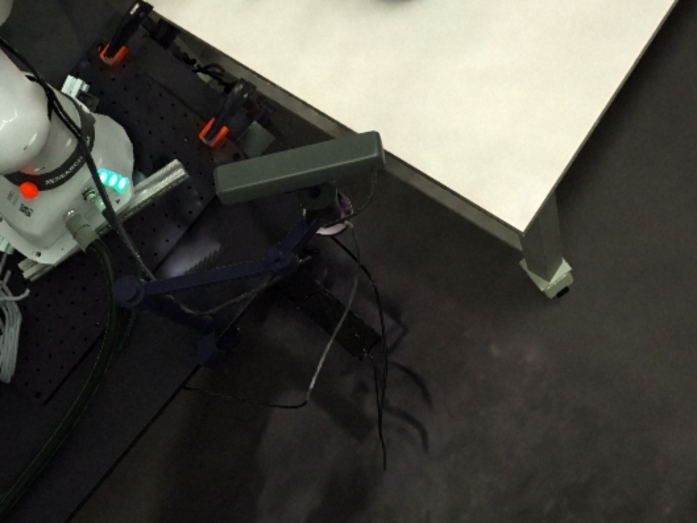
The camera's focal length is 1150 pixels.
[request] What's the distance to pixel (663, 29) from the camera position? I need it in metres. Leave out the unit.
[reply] 2.34
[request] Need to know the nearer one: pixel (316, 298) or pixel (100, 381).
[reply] pixel (100, 381)
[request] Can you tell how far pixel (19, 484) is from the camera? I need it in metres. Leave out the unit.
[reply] 1.58
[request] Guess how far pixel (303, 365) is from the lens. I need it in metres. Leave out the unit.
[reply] 2.36
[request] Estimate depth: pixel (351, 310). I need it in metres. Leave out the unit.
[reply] 2.36
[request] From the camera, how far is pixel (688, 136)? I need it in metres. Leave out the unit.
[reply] 2.29
